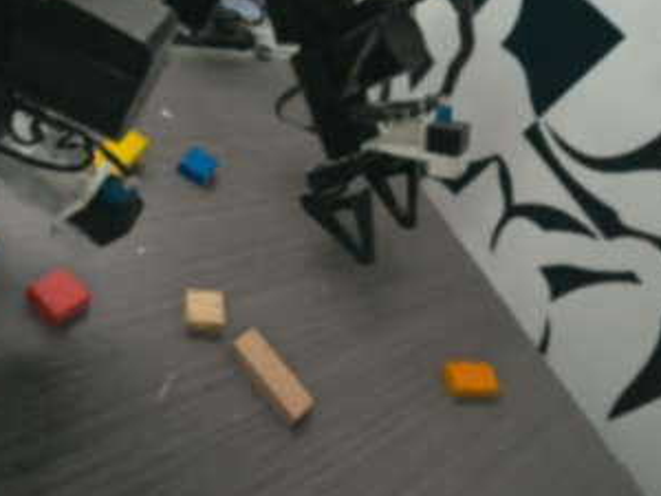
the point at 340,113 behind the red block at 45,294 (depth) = 11.4 centimetres
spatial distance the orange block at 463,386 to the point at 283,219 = 23.8 centimetres
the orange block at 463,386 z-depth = 55.9 centimetres
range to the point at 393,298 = 59.8 centimetres
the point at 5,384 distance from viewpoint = 36.7 centimetres
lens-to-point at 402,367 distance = 55.2 centimetres
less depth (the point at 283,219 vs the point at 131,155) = the point at 131,155
